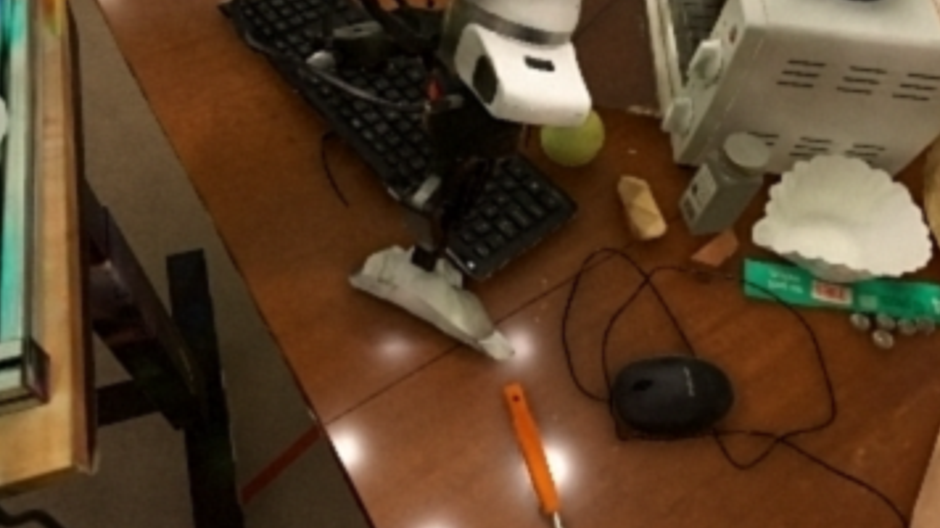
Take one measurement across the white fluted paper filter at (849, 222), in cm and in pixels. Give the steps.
Real size ≈ 12.6 cm
Edges: (821, 279), (877, 169)
Apparent size = √((877 - 821)² + (279 - 169)²) = 123 px
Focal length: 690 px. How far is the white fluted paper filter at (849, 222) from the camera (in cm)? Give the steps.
Depth = focal length · real size / apparent size = 690 · 12.6 / 123 = 70.7 cm
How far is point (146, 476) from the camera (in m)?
1.24
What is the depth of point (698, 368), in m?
0.57
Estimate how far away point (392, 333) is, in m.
0.60
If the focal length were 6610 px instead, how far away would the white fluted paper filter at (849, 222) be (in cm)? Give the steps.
Depth = focal length · real size / apparent size = 6610 · 12.6 / 123 = 677.1 cm
